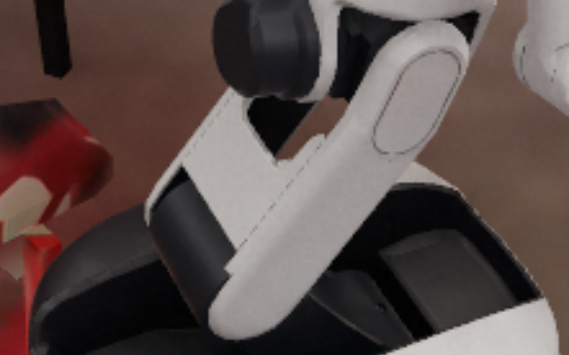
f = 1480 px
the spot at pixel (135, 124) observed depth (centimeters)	292
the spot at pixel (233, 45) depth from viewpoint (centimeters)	176
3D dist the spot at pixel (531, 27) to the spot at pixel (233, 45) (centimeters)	40
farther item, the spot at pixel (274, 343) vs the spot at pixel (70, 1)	spot at pixel (70, 1)
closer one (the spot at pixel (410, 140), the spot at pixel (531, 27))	spot at pixel (531, 27)
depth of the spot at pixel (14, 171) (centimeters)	233
